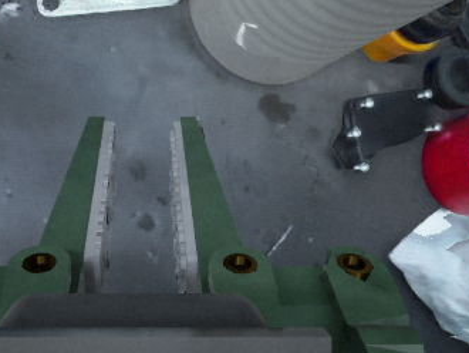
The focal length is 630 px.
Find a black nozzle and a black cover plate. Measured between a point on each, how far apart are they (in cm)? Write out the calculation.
Black nozzle: pixel (459, 83), depth ≈ 31.3 cm
Black cover plate: pixel (361, 114), depth ≈ 31.3 cm
Offset across the image ≈ 5.0 cm
Depth offset = 31.3 - 31.3 = 0.0 cm
Total distance = √(offset across the image² + depth offset²) = √(5.0² + 0.0²) = 5.0 cm
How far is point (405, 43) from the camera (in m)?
0.297
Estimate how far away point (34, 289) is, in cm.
10.5
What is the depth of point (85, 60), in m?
0.292
